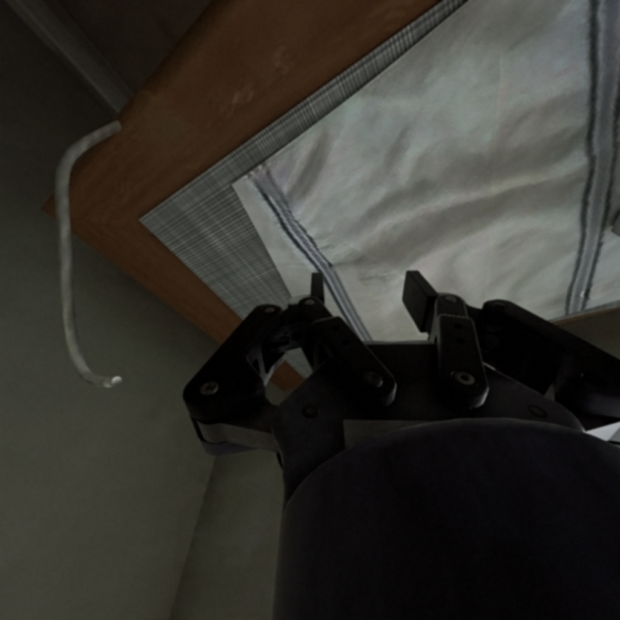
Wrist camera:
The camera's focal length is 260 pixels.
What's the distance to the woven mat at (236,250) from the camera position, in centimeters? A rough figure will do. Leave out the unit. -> 28
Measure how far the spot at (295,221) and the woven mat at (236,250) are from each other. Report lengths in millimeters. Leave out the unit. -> 76
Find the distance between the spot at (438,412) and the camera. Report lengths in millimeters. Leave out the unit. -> 71
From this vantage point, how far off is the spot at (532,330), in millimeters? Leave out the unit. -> 99
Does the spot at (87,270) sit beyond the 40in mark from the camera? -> No.
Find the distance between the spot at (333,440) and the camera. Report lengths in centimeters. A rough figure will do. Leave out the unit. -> 7
